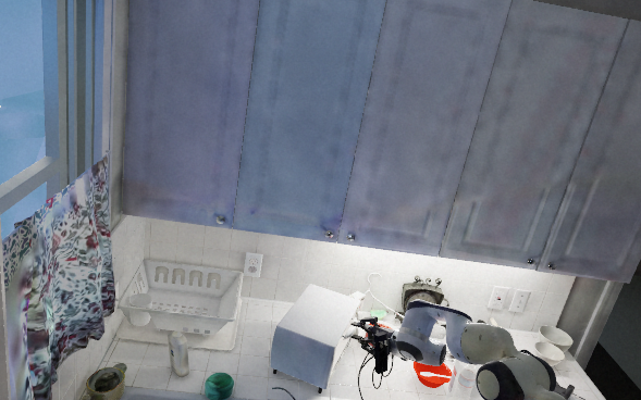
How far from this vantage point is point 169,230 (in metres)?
2.126

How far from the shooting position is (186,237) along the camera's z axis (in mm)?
2141

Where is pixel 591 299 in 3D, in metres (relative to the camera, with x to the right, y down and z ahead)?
(1.257, 0.462, 2.351)

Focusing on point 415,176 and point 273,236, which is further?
point 273,236

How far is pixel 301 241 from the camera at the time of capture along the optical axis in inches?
85.50

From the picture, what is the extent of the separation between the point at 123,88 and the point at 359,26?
766 millimetres

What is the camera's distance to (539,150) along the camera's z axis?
1732mm

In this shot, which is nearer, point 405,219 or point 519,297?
point 405,219

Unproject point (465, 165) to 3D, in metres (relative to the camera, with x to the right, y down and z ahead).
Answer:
(0.499, -0.118, 1.744)

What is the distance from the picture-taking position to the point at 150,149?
1.673 metres

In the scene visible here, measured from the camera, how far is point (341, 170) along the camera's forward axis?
1.727 meters

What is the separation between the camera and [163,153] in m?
1.679

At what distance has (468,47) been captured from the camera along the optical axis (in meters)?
1.592

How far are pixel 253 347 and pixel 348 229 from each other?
0.607 m

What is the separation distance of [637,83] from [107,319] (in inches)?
76.69

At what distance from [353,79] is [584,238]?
3.432 ft

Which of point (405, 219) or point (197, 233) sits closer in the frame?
point (405, 219)

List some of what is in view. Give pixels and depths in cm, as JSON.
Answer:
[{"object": "cabinet door", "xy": [325, 92], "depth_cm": 162.7}, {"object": "green container", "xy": [219, 382], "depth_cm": 169.0}, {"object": "white dish rack", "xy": [133, 308], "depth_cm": 184.4}, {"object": "toaster oven", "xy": [305, 335], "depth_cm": 174.9}]
